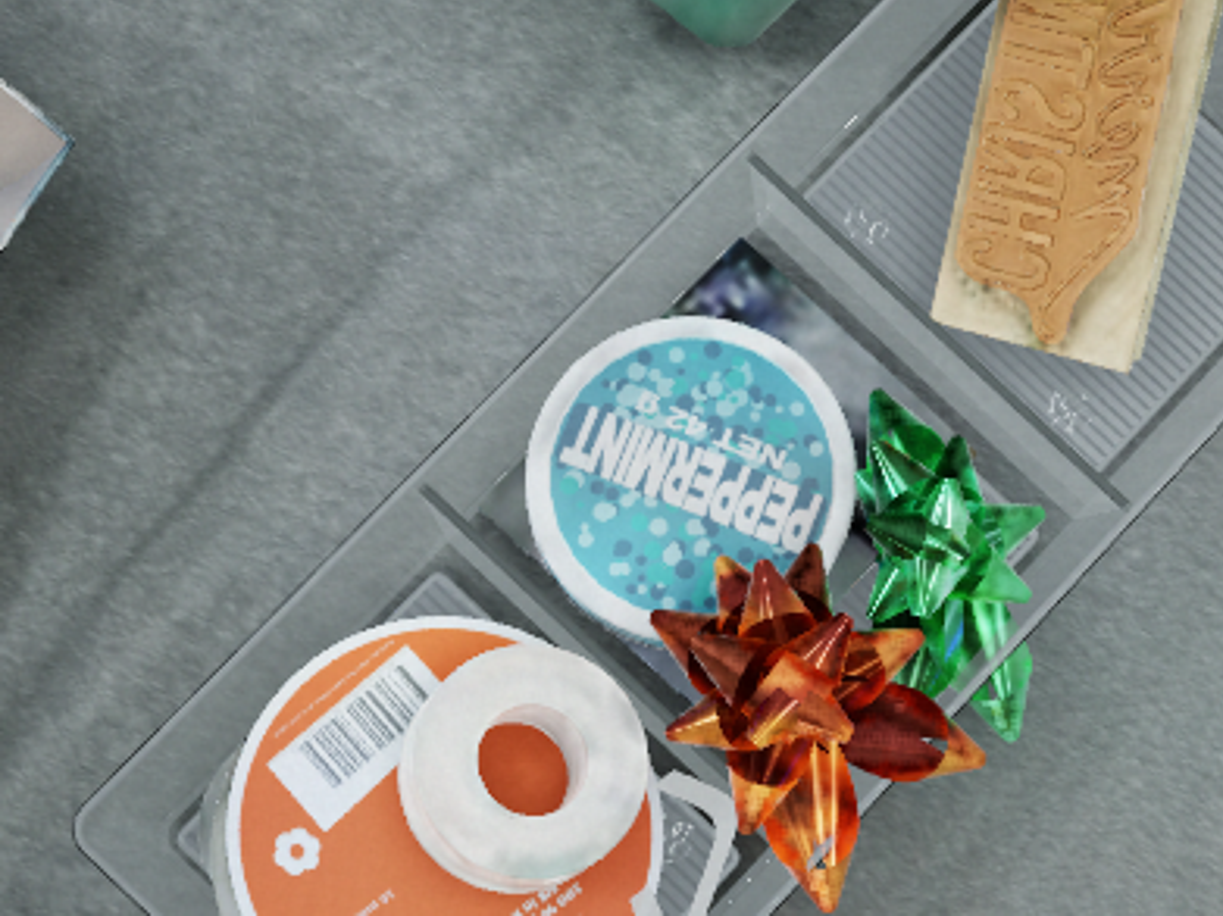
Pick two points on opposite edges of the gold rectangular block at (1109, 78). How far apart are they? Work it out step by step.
Real size ~ 5.3 cm
Edge pixels: (988, 50), (1200, 100)
Size in pixels = sqrt((1200 - 988)**2 + (100 - 50)**2) = 218 px
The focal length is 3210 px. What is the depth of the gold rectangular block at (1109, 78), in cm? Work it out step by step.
Depth = focal length * real size / size in pixels = 3210 * 5.3 / 218 = 78.0 cm
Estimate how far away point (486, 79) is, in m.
0.81
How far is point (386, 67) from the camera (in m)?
0.81
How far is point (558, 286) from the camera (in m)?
0.80
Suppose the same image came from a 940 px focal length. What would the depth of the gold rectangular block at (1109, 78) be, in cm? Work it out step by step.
Depth = focal length * real size / size in pixels = 940 * 5.3 / 218 = 22.9 cm
